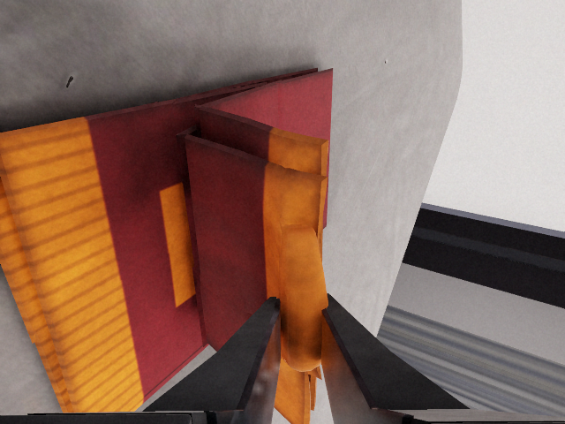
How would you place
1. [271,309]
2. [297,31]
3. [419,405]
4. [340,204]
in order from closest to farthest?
[419,405] < [271,309] < [297,31] < [340,204]

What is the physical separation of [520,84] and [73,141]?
0.870 meters

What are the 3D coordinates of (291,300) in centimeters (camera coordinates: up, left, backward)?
(-2.4, -0.3, -11.2)

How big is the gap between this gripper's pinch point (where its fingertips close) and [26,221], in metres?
0.099

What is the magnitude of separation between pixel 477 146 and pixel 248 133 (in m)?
1.039

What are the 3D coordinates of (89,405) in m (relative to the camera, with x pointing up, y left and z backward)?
(-0.086, 0.086, -0.182)

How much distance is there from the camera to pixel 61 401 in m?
0.175

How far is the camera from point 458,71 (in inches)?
29.32

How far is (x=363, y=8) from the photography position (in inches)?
13.84

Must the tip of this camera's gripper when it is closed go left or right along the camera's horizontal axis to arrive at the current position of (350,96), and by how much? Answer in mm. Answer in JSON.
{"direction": "right", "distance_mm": 56}

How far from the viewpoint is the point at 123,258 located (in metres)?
0.179

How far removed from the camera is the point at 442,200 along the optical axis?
1419 mm

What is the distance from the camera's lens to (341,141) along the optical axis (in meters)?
0.375

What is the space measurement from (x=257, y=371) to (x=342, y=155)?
1.046ft

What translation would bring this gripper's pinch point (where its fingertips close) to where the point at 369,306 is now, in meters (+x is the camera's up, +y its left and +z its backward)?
(-0.106, -0.120, -0.462)

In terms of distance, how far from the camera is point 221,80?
0.222 m

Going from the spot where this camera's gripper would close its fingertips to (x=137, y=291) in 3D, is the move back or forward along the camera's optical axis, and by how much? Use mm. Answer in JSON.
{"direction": "forward", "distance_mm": 63}

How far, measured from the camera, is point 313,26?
0.290 meters

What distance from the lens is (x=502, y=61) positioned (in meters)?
0.759

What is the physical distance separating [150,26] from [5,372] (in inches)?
5.94

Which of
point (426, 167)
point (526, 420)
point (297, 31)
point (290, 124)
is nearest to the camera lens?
point (526, 420)

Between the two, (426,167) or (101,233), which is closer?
(101,233)

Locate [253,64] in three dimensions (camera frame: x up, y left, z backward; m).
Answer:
(0.088, 0.017, -0.242)

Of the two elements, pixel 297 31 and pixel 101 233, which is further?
pixel 297 31

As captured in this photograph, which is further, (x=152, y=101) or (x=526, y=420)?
(x=152, y=101)

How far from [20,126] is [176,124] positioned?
0.210 ft
